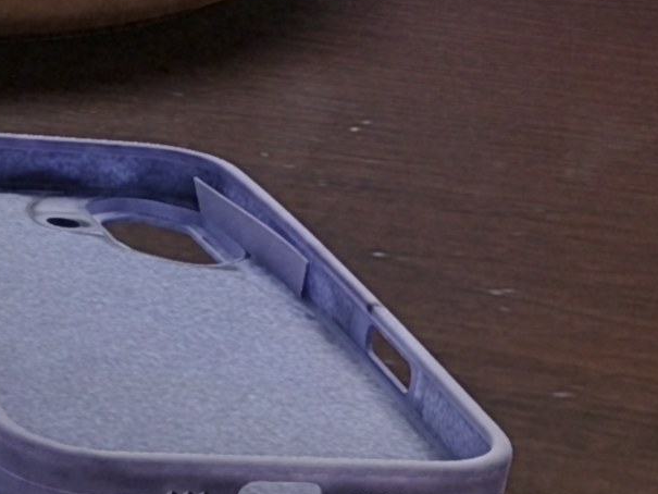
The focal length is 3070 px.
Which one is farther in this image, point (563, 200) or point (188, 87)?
point (188, 87)

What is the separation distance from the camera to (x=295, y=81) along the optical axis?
68.8 cm

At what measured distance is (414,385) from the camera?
459mm

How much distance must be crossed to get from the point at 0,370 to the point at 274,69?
0.852ft

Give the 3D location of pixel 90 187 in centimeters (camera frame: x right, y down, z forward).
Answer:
(-4.2, -1.1, 54.7)

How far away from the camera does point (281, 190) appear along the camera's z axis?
61.4cm

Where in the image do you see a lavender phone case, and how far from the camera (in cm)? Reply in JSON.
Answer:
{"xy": [39, 301], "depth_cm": 47.8}

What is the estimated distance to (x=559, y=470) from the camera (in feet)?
1.592

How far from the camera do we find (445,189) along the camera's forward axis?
24.32 inches

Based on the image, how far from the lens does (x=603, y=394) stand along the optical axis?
0.516 metres

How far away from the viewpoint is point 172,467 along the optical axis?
0.401 m

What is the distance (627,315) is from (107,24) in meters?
0.196

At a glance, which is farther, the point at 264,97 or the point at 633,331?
the point at 264,97

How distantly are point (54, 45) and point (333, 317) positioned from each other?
235 mm

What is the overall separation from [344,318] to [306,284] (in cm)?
1.7

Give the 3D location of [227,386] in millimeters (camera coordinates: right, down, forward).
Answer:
(-15, 21, 456)

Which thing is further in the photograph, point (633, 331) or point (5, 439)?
point (633, 331)

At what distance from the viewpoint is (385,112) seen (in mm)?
667
